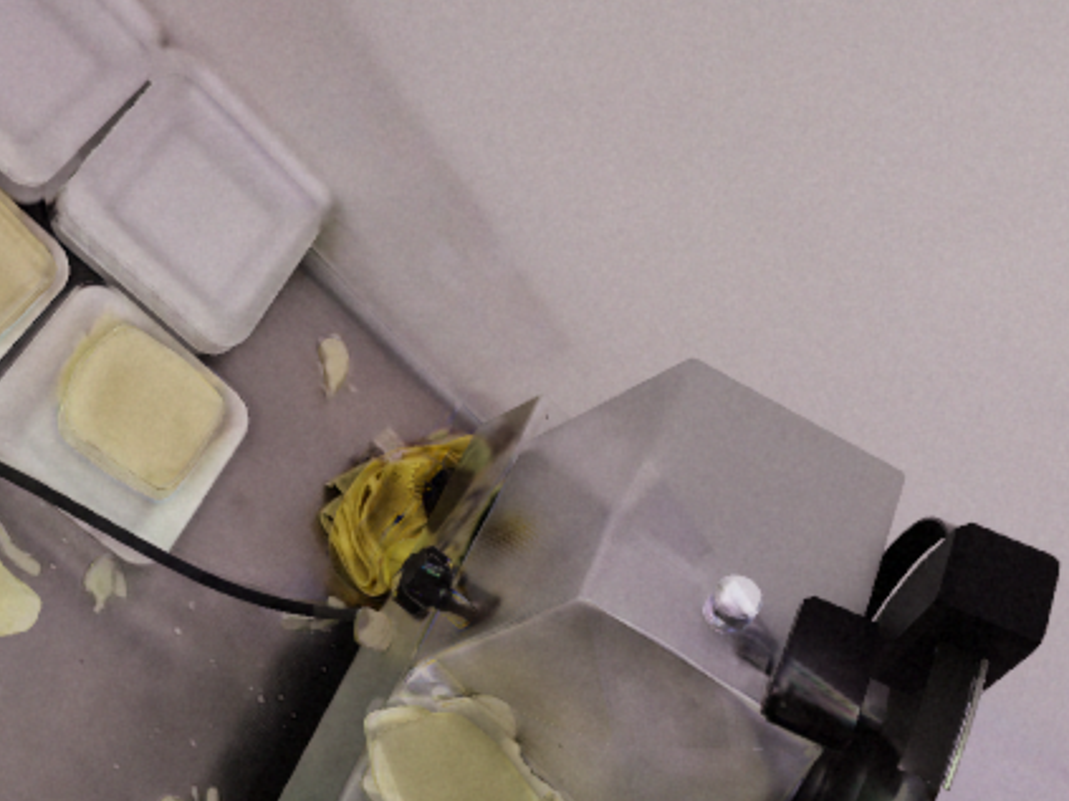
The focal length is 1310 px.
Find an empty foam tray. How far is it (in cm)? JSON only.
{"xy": [150, 170], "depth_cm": 87.5}
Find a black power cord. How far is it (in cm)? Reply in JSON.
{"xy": [286, 605], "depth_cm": 79.0}
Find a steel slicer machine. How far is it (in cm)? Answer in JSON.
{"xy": [630, 524], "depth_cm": 70.4}
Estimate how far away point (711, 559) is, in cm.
69.4
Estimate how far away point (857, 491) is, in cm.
72.3
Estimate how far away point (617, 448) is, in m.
0.76
